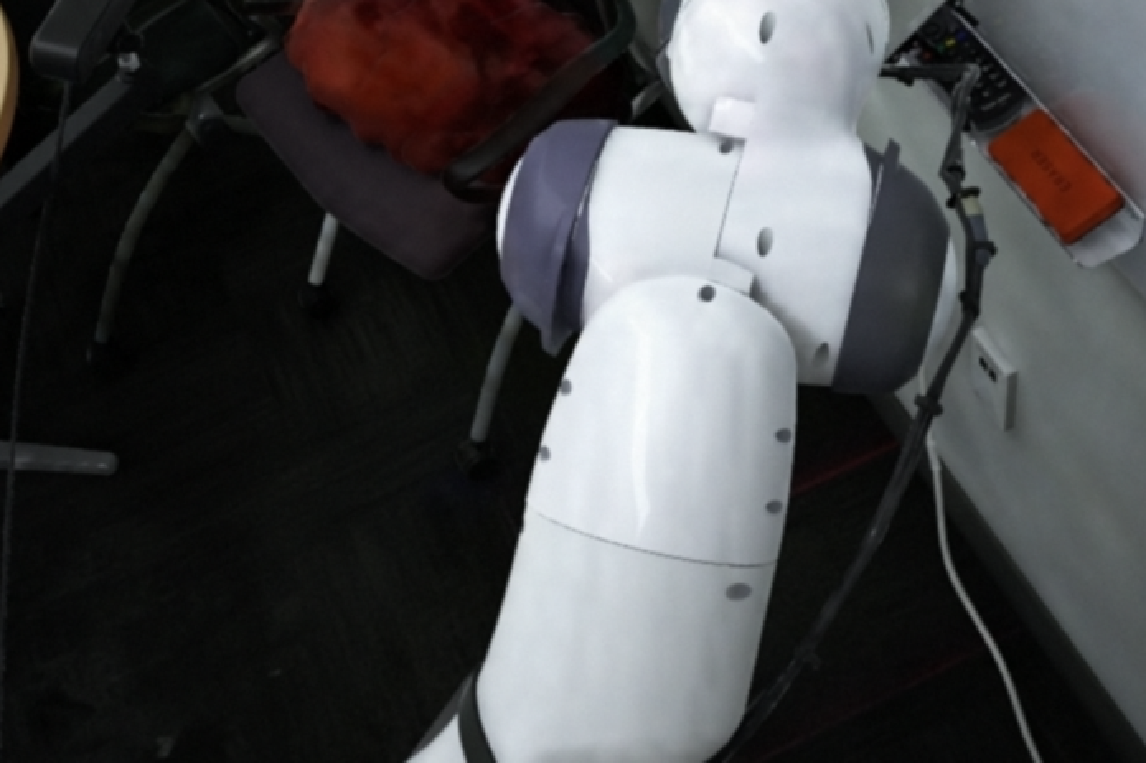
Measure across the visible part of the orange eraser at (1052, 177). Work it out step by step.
Real span ~ 5.3 cm
Opposite edges: (1028, 199), (1081, 154)
Apparent span = sqrt((1081 - 1028)**2 + (199 - 154)**2) = 70 px
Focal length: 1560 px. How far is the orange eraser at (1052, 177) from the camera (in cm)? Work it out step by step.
Distance = focal length * real span / apparent span = 1560 * 5.3 / 70 = 118.1 cm
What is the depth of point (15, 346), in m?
2.614
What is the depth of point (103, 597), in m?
2.275
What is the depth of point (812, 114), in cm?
74.0
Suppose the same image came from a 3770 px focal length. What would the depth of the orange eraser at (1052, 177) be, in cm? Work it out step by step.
Distance = focal length * real span / apparent span = 3770 * 5.3 / 70 = 285.4 cm
